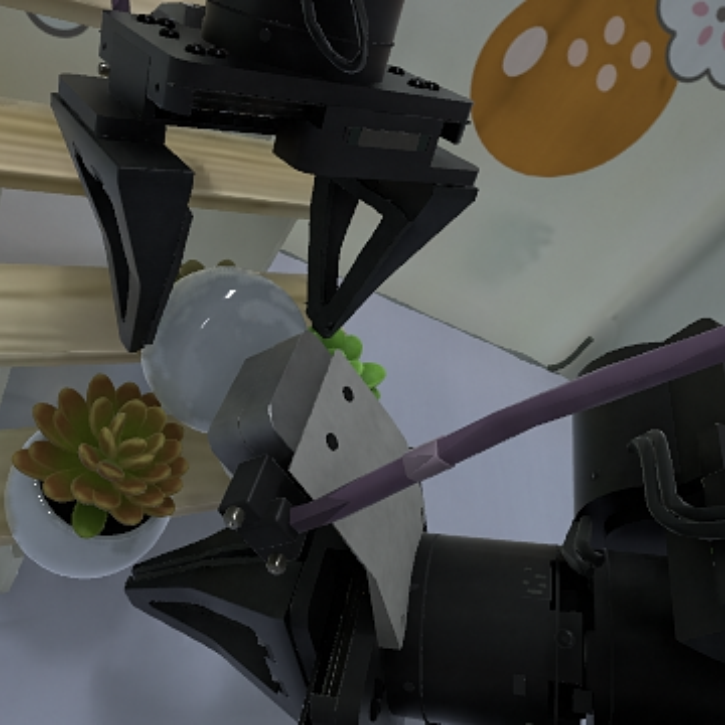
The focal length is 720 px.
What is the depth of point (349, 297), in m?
0.27
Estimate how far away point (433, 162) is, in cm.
23.4
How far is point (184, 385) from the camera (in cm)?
25.7
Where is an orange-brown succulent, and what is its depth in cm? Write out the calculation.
Position in the image: (67, 470)
Edge pixels: (62, 575), (127, 382)
Size in the image = sqrt((127 - 62)^2 + (575 - 382)^2) = 204 px
True size ≈ 7.6 cm
Distance = focal length * true size / size in the image = 720 * 7.6 / 204 = 26.8 cm
